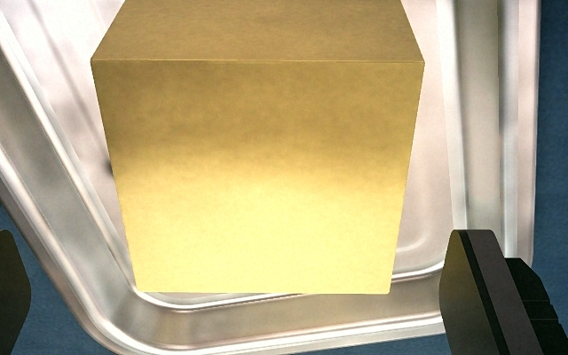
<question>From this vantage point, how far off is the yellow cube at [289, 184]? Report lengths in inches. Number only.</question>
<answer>5.6</answer>
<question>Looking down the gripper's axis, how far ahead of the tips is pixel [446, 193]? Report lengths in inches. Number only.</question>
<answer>3.5</answer>
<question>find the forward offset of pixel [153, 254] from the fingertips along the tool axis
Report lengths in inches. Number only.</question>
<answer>0.8</answer>
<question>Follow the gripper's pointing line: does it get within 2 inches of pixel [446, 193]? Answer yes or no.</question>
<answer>No</answer>
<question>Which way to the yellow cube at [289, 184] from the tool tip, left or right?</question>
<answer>right</answer>
